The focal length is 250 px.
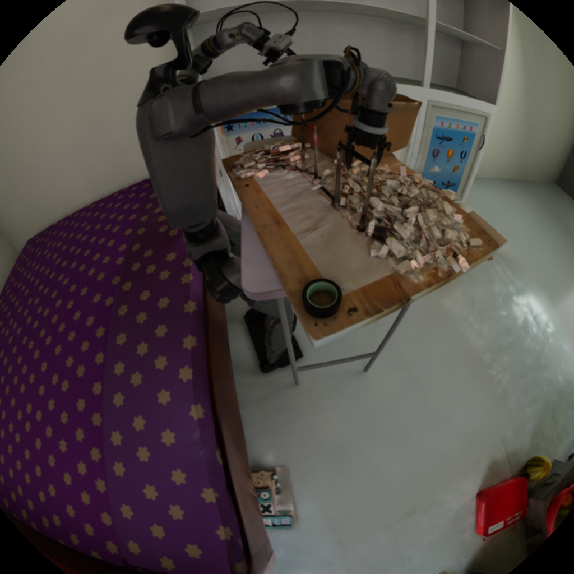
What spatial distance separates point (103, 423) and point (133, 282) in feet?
1.823

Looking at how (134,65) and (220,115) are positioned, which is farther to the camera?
(134,65)

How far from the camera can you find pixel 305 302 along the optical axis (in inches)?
12.59

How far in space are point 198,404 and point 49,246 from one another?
1650 mm

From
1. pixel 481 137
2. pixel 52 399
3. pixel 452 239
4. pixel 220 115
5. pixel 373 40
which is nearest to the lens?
pixel 220 115

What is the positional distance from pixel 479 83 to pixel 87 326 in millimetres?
2774

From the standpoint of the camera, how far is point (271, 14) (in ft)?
2.675

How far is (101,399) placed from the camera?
0.600 metres

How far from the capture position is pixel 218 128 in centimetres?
103.9

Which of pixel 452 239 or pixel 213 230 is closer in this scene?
pixel 452 239

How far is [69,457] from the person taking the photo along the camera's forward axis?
0.465 metres

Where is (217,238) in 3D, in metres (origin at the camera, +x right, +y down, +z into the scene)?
(-0.171, -0.120, 0.592)

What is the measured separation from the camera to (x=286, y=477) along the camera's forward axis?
825 millimetres

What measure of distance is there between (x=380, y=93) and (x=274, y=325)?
72.2 cm

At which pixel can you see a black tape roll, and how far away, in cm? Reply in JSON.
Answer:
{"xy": [337, 292], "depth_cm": 32.4}

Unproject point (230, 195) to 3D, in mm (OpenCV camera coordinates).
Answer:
(-331, -535, 1374)

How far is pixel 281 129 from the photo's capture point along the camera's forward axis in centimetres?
111.1

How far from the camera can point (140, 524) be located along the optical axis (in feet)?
1.231
